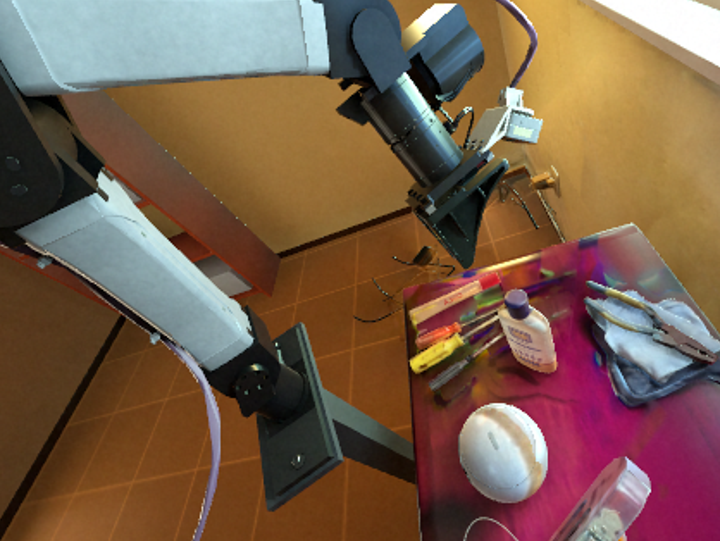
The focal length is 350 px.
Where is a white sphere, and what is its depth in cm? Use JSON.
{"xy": [500, 471], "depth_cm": 37.2}
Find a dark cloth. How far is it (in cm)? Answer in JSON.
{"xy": [631, 386], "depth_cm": 42.9}
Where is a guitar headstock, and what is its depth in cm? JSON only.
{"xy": [619, 497], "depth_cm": 27.7}
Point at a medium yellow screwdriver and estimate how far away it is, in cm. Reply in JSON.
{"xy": [445, 348], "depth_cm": 54.9}
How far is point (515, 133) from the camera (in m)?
0.347
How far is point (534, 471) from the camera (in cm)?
37.5
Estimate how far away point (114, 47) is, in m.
0.204
